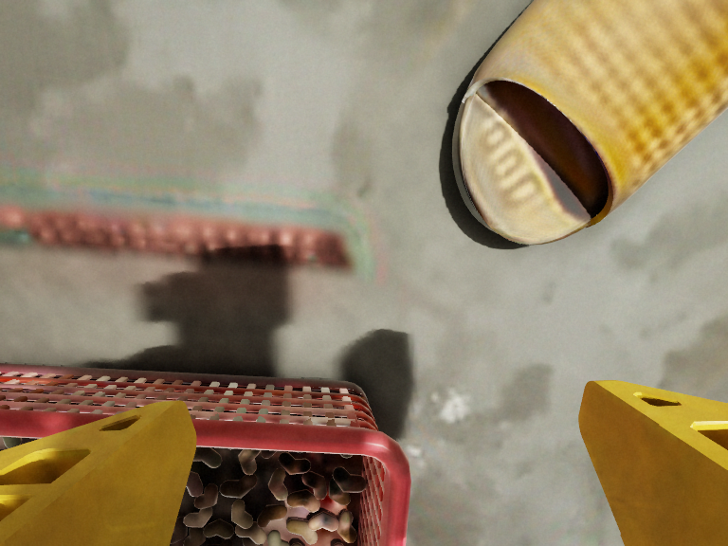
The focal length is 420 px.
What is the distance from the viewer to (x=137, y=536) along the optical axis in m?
0.075

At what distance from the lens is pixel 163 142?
0.209 m

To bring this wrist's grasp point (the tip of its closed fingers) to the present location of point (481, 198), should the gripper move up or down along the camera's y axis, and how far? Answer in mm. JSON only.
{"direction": "up", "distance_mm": 64}

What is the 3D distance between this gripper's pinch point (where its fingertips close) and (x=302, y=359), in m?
0.151

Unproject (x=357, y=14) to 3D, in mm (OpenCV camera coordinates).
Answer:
(-3, -119, 194)

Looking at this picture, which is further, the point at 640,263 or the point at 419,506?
the point at 419,506

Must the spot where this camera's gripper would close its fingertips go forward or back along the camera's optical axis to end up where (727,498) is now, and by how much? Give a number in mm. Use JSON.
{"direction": "back", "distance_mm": 38}

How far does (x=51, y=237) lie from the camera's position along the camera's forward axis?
0.222 metres

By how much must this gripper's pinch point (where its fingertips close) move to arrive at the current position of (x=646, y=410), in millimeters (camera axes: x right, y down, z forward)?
(44, -6, -21)

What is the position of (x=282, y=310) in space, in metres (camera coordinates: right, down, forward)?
(-0.044, 0.020, 0.231)

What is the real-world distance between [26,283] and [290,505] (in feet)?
0.616

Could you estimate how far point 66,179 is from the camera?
0.704 ft

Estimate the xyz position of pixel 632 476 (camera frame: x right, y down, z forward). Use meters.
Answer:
(0.048, 0.036, 0.075)

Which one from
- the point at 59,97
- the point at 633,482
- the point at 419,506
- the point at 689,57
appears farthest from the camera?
the point at 419,506

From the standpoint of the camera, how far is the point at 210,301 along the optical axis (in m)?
0.230

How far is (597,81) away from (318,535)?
268 mm

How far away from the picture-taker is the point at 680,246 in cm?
21.9

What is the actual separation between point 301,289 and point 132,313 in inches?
3.73

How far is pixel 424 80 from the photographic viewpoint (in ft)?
0.658

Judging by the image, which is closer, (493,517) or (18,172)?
(18,172)

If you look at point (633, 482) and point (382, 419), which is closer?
point (633, 482)

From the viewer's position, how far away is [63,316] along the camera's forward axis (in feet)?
0.765

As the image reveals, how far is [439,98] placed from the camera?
20.3 centimetres

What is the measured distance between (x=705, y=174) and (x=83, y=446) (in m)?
0.269

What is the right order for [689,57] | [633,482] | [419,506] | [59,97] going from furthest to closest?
1. [419,506]
2. [59,97]
3. [689,57]
4. [633,482]

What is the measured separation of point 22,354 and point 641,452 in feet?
0.963

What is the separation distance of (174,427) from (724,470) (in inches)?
3.66
